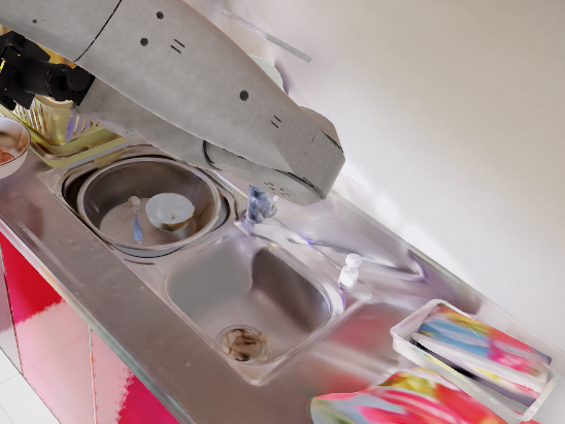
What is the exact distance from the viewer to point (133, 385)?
4.133 ft

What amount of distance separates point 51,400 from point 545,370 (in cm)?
121.1

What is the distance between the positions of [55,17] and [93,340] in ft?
2.81

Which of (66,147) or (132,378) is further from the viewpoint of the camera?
(66,147)

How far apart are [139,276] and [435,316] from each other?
22.66 inches

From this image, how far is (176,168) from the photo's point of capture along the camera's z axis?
160.9 centimetres

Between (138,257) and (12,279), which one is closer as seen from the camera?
(138,257)

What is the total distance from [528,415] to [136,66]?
2.739 ft

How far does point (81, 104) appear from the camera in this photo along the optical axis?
102.3 cm

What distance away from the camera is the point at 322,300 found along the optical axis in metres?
1.38

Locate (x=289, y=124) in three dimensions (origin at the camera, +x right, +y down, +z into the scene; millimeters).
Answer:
(7, -96, 731)

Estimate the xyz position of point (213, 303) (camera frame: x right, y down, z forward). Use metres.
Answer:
(-0.154, 0.206, 1.503)

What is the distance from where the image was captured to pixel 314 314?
55.55 inches

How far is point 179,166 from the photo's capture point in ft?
5.26

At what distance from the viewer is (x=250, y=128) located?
70.3 centimetres

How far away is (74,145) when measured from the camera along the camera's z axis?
158.2cm

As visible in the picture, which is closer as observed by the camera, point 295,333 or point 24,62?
point 24,62
